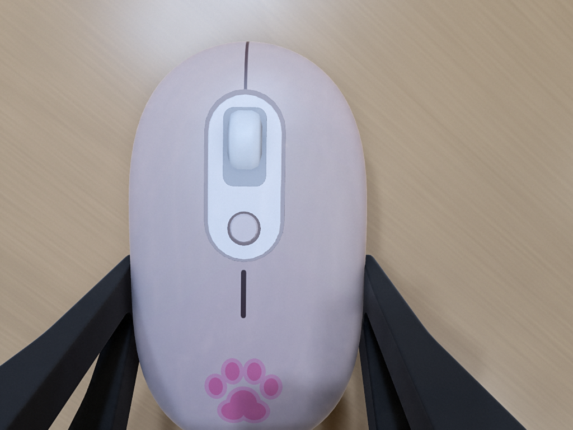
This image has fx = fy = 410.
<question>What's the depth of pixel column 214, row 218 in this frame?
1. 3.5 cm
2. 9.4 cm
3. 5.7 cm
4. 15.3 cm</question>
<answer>2.</answer>
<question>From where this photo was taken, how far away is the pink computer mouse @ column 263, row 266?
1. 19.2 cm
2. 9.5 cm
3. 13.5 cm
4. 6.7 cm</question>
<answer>2.</answer>
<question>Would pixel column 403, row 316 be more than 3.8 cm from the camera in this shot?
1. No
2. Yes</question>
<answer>2.</answer>
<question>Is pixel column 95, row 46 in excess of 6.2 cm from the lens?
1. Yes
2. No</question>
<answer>1.</answer>
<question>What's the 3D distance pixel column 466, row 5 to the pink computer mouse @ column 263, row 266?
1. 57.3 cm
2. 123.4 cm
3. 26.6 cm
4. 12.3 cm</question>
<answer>4.</answer>
